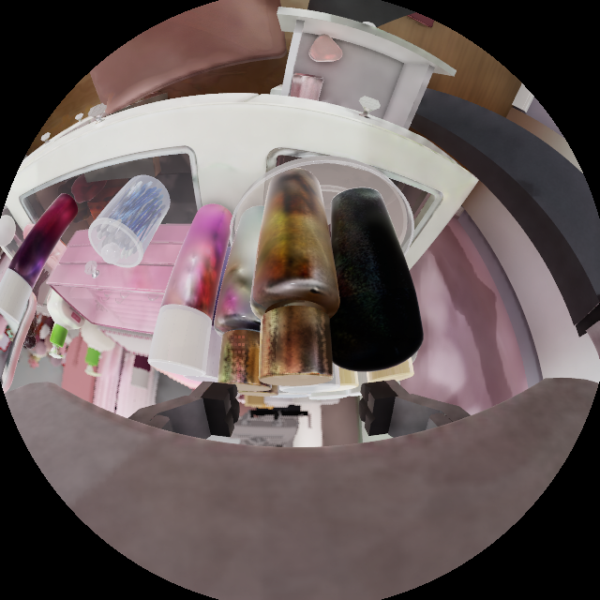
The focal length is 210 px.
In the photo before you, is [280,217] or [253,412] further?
[253,412]

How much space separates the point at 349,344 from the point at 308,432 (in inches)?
8.55

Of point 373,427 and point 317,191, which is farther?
point 317,191

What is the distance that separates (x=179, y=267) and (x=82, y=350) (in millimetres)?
329

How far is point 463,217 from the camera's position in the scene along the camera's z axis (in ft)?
2.961

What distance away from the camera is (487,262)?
76.8 centimetres

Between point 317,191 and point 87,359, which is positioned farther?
point 87,359

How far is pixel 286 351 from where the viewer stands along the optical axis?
9.5 cm

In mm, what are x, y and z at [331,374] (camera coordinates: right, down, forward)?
(15, 36, 100)

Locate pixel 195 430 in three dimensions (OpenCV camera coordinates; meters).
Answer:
(-0.038, 0.048, 0.061)

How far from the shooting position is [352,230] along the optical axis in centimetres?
17.2

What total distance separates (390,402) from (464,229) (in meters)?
1.299

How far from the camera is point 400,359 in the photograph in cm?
12.1

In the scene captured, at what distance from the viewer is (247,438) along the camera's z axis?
250mm

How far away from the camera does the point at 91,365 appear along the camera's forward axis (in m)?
0.234

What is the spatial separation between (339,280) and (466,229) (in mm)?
1221

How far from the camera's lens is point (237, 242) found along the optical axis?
185 mm

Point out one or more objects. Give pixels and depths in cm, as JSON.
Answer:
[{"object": "white lotion pump bottle", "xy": [67, 319], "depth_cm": 19.9}, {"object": "purple-red bottle", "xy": [75, 209], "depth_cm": 16.1}, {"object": "black bottle", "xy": [382, 262], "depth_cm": 15.0}]
